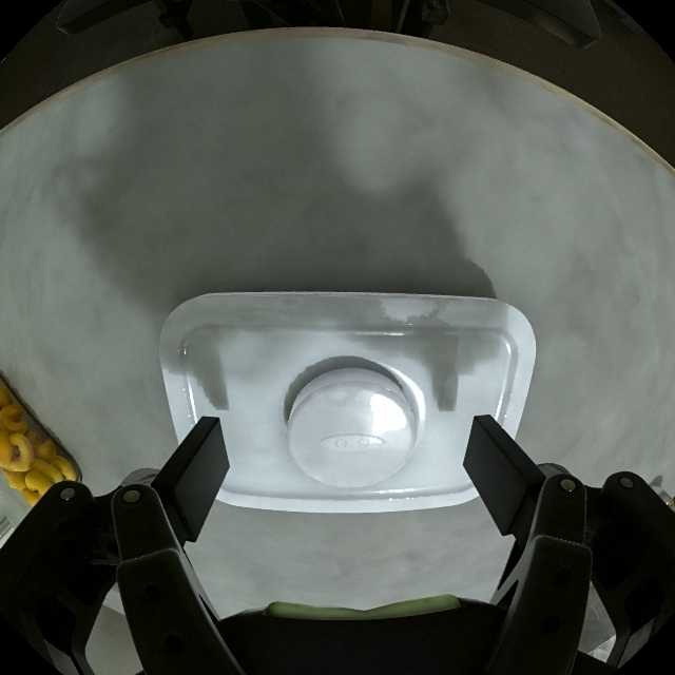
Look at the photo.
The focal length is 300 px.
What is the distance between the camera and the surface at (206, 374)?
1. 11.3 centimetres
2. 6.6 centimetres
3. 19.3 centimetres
1
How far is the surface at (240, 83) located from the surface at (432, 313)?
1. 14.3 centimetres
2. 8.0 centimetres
1
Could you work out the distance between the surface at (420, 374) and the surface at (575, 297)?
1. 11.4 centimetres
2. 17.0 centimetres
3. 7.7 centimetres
1
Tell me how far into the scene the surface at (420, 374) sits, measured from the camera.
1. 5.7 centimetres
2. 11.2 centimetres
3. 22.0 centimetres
2
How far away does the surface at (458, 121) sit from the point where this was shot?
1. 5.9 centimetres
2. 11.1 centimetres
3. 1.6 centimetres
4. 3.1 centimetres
2
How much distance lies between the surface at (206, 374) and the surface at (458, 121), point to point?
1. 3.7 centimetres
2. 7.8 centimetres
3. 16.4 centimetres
3
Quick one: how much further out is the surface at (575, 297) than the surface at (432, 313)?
3.0 centimetres
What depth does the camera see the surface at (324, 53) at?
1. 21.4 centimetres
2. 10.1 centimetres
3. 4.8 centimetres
2
